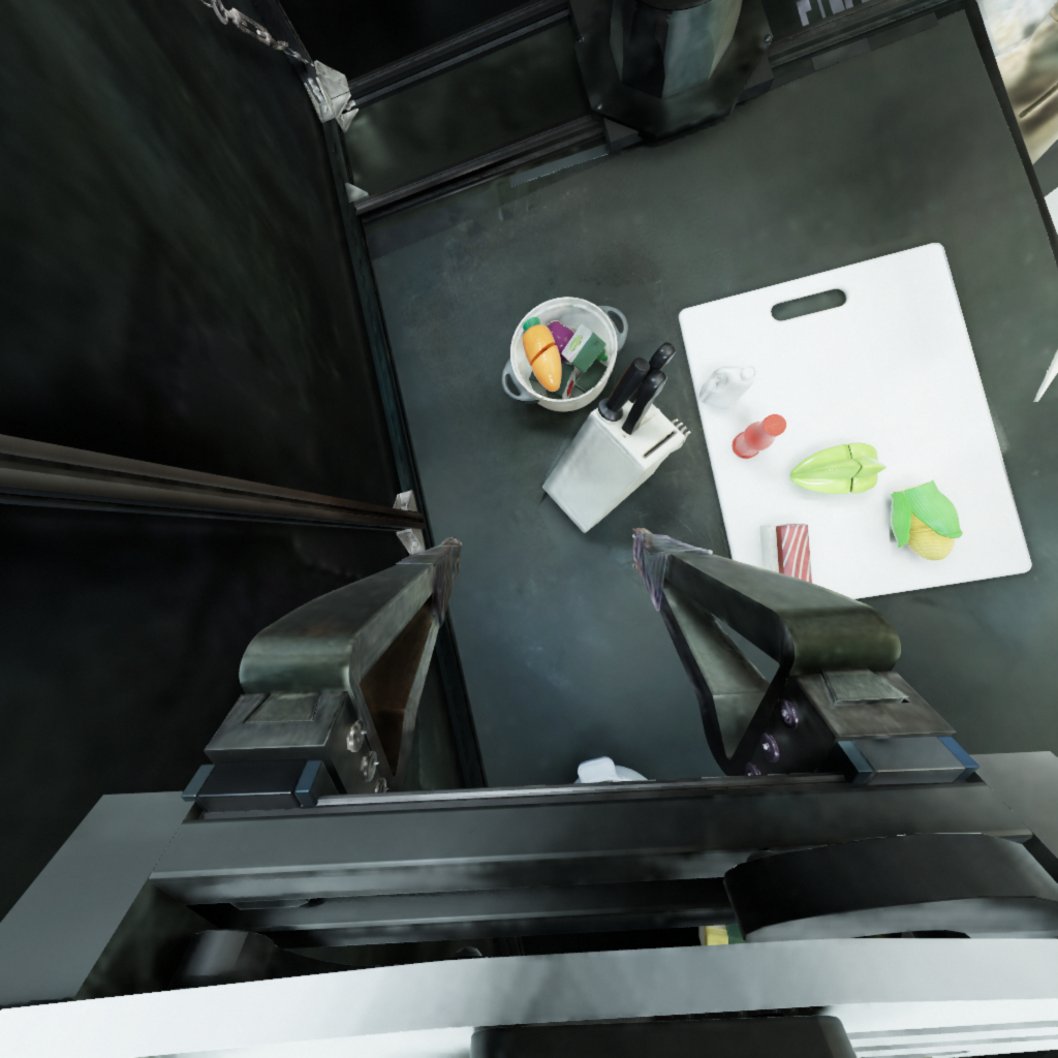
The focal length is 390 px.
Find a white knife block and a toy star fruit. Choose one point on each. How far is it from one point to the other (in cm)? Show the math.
White knife block: pixel (587, 480), depth ≈ 38.7 cm
Toy star fruit: pixel (822, 475), depth ≈ 39.3 cm
Gap in the image plane ≈ 24.0 cm
Depth gap = 39.3 − 38.7 = 0.6 cm
Distance = √(gap in the image plane² + depth gap²) = √(24.0² + 0.6²) = 24.0 cm
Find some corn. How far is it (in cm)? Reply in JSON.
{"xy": [924, 498], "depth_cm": 37.4}
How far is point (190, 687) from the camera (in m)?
0.198
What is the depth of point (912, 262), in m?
0.418
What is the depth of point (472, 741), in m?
0.461
